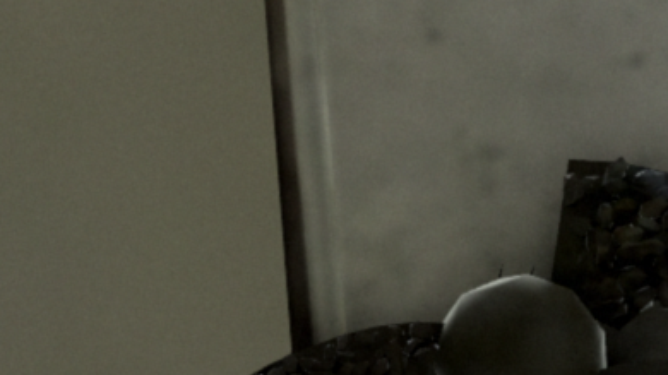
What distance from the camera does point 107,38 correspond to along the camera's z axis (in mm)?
1825

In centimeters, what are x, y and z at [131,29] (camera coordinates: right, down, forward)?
(-9.7, -7.5, 182.7)

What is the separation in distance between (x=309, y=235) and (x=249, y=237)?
94.4cm

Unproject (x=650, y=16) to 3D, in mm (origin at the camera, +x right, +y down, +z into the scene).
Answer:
(70, -38, 847)

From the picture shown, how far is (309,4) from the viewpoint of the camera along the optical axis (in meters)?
0.85

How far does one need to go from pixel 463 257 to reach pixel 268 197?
3.147 feet

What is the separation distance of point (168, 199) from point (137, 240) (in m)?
0.03

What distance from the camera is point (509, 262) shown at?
2.685 ft

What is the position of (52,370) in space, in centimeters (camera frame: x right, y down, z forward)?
(-12.8, 8.3, 173.7)

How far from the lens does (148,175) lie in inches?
70.32

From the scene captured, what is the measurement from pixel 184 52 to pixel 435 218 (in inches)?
39.42

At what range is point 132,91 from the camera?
5.937 feet

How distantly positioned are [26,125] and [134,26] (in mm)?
73

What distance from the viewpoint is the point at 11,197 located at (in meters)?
1.78

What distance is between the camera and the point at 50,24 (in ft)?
6.01

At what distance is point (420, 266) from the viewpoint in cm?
81.9

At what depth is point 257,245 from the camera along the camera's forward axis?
5.788ft

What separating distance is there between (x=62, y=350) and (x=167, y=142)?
0.12 meters
